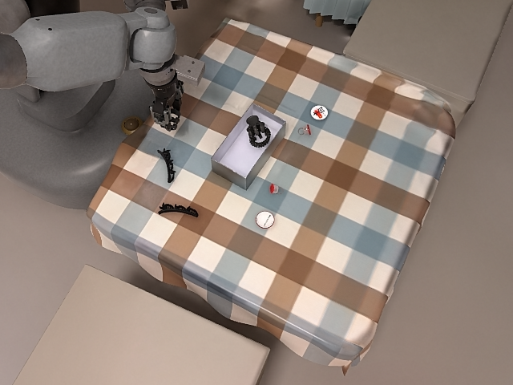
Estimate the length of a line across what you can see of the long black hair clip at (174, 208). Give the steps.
True size: about 8.7 cm
Edge pixels: (159, 208), (196, 210)
Size in pixels = sqrt((196 - 159)^2 + (210 - 208)^2) = 37 px
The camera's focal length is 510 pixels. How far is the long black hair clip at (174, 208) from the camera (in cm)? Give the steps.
Distance = focal length * true size / size in pixels = 510 * 8.7 / 37 = 119.9 cm
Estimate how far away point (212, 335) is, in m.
1.044
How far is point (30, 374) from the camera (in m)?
1.008
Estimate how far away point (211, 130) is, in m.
1.308
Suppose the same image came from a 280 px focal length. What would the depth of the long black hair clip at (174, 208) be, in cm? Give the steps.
Distance = focal length * true size / size in pixels = 280 * 8.7 / 37 = 65.8 cm
